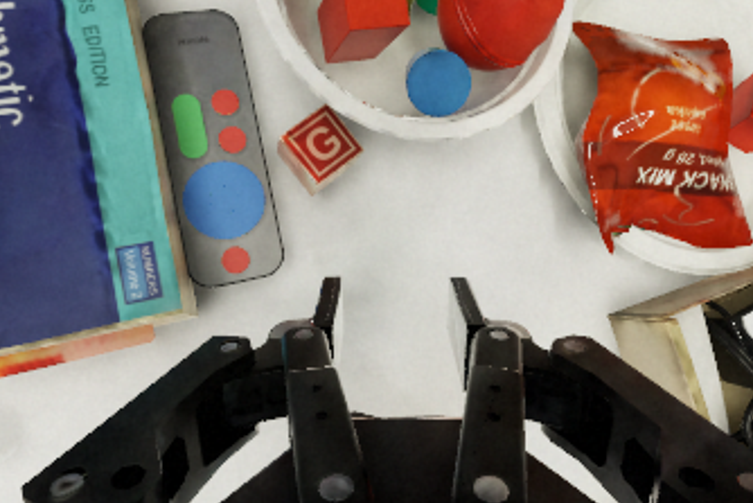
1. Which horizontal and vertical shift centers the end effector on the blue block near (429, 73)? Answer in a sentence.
Translate 0.7 in to the right and 2.9 in up.
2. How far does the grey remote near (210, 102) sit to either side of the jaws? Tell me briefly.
Roughly 3.6 in to the left.
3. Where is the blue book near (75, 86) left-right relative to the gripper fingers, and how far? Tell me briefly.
Just about 5.2 in to the left.
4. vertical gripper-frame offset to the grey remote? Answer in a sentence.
I'd say 2.3 in up.
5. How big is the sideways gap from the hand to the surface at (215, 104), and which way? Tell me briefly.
3.5 in to the left, roughly.
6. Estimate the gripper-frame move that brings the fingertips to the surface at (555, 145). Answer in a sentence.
The hand-frame displacement from the fingertips to the surface at (555, 145) is 3.6 in to the right, 1.3 in up and 4.8 in forward.
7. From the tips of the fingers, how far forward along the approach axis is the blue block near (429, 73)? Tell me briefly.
3.1 in ahead.
